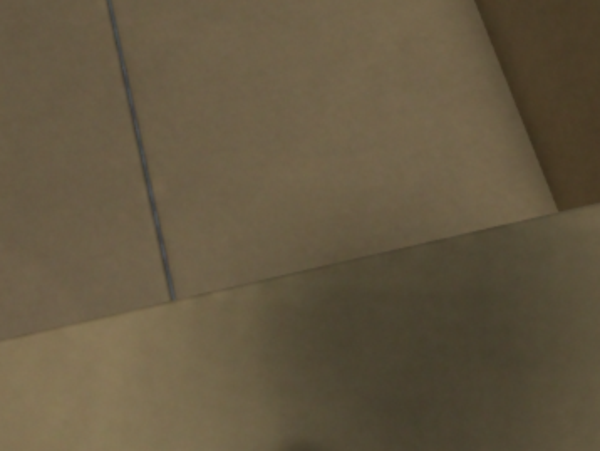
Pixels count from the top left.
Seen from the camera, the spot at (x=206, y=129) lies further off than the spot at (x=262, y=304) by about 7.6 inches.
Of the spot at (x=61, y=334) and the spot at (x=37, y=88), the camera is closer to the spot at (x=61, y=334).
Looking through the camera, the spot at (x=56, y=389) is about 4.6 inches away.
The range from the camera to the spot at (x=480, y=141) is 12.5 inches.
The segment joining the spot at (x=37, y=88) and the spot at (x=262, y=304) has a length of 8.5 inches.
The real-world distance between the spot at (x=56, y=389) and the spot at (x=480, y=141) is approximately 8.6 inches.
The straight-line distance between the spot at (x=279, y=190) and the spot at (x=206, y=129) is 1.1 inches.
